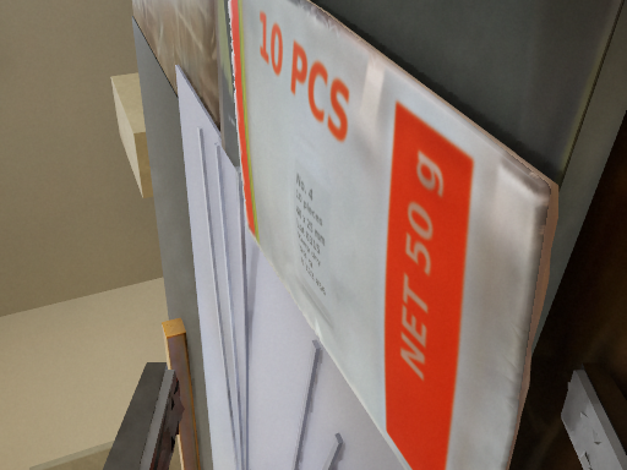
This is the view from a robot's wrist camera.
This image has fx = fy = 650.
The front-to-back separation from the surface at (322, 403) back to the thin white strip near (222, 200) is 4.0 inches.
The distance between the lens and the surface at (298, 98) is 8.3 inches.
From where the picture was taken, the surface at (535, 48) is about 4.9 inches away.
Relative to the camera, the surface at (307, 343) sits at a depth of 12.9 inches.
